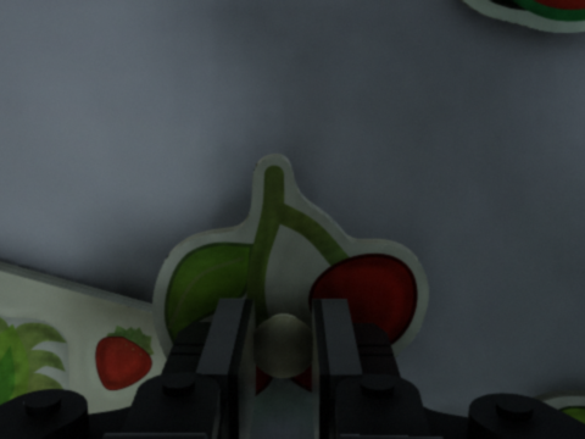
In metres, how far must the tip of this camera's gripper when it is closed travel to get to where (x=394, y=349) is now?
0.025

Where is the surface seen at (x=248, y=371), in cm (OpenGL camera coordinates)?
(-0.8, -2.7, -14.3)

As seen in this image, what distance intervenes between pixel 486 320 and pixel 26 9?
142mm

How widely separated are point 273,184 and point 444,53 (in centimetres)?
6.5

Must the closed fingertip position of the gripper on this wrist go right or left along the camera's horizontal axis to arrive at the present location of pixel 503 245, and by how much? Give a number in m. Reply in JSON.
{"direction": "right", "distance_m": 0.057}

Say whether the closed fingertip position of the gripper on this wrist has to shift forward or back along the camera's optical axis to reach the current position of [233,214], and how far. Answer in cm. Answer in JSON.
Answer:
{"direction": "forward", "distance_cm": 5.2}

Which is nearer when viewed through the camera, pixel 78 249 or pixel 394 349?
pixel 394 349

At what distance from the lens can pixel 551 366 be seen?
21.8 cm

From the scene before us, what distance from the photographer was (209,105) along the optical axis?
0.655ft

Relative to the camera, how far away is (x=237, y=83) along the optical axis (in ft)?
0.650

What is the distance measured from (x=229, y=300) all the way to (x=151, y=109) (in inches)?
2.63

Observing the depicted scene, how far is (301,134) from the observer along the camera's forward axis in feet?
0.661

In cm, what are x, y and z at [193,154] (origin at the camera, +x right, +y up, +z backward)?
(-2.5, 1.7, -20.3)

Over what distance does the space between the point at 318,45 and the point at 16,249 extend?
95 mm

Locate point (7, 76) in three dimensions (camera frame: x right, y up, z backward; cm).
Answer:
(-7.1, 3.6, -19.8)

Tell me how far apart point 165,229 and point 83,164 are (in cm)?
2.7

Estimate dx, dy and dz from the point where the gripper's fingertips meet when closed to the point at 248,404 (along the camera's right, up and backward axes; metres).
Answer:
(-0.006, -0.006, 0.011)

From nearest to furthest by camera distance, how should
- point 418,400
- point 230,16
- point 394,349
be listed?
point 418,400, point 394,349, point 230,16

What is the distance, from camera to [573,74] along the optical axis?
197 millimetres

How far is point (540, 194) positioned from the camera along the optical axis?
206 millimetres

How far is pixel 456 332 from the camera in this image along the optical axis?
216 millimetres

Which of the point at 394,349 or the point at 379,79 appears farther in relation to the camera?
the point at 379,79

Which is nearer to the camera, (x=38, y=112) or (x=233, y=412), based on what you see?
(x=233, y=412)

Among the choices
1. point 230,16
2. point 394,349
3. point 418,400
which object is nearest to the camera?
point 418,400

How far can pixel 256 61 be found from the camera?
19.7 cm

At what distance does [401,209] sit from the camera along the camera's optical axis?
0.207 m
